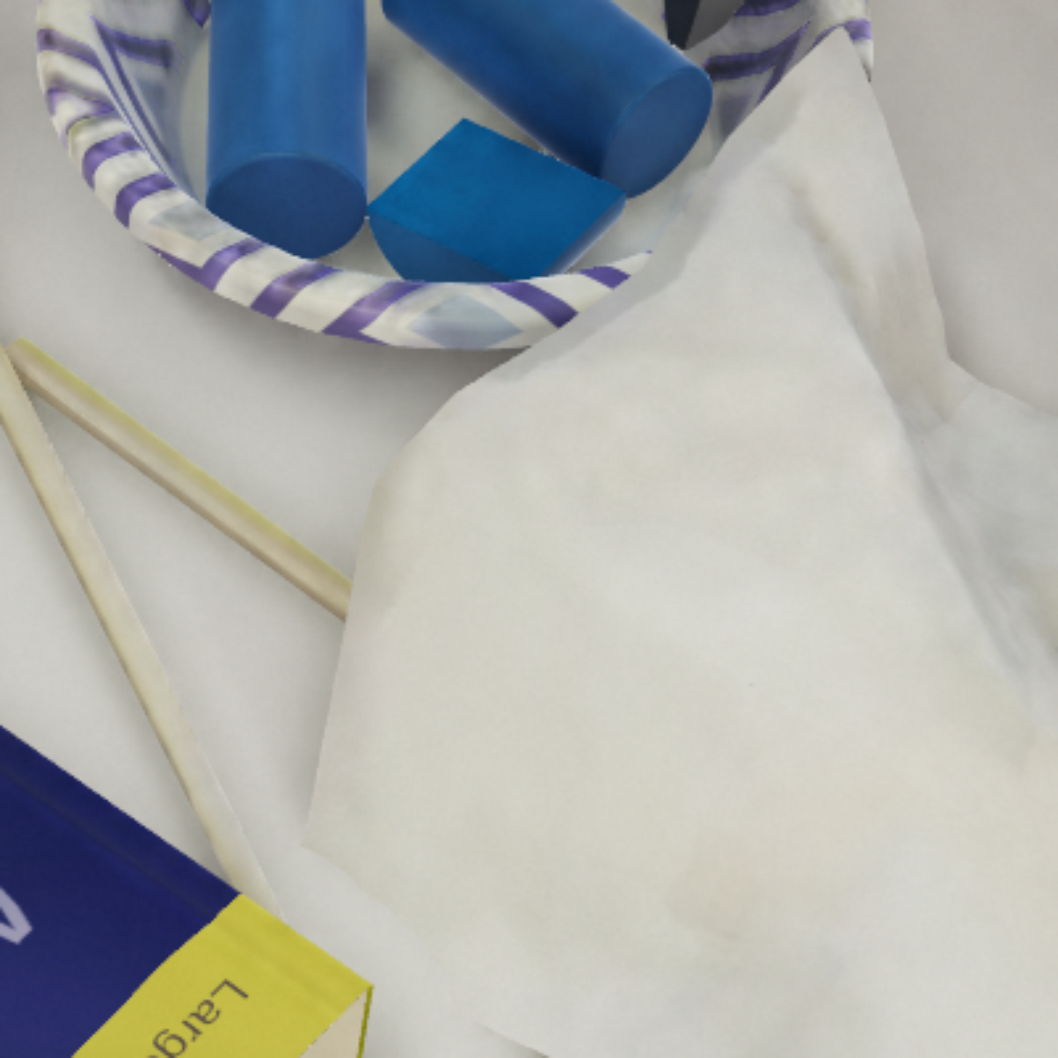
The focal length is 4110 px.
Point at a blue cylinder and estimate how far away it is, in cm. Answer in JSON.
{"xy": [581, 109], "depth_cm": 74.1}
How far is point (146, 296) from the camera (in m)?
0.75
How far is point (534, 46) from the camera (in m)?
0.75
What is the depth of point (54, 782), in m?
0.62
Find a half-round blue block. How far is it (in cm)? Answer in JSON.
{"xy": [431, 236], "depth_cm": 72.9}
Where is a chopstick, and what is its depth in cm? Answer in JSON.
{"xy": [96, 410], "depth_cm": 72.3}
